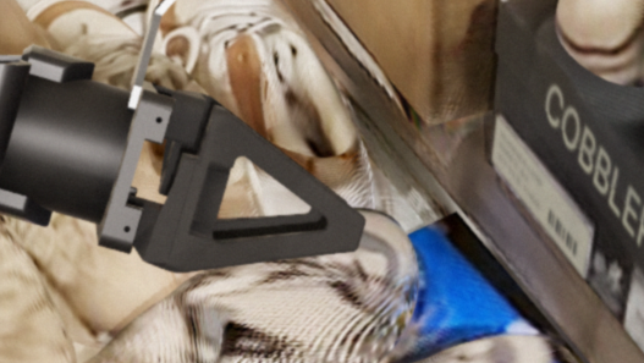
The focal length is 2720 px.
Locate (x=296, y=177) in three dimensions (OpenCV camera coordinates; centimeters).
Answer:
(-1.0, -0.1, 108.7)

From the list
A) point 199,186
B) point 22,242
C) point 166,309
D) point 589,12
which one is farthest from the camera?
point 22,242

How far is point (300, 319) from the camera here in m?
1.335

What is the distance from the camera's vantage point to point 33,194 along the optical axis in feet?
3.623

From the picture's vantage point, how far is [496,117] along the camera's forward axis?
1.338 m

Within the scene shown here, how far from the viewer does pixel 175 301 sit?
4.327ft

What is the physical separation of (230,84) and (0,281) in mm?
176

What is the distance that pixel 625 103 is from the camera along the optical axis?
1.237m

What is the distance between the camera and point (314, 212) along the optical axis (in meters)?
1.167

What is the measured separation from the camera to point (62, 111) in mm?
1095

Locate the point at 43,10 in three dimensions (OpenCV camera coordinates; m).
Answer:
(-0.158, -0.097, 1.540)

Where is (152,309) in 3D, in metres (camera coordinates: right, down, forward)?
(-0.083, 0.062, 1.320)

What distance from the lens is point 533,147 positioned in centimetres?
131.3

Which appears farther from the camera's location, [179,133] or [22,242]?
[22,242]

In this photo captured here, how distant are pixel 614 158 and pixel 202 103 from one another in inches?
8.73

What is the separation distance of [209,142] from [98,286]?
1.139ft

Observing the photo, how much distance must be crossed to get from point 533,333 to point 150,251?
1.276ft

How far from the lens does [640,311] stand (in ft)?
4.184

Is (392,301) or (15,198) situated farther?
(392,301)

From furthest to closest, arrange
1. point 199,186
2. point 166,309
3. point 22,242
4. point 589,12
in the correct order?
point 22,242 → point 166,309 → point 589,12 → point 199,186

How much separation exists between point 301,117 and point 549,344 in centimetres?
21.8

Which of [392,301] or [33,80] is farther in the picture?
[392,301]

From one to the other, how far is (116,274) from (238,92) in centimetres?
12.9
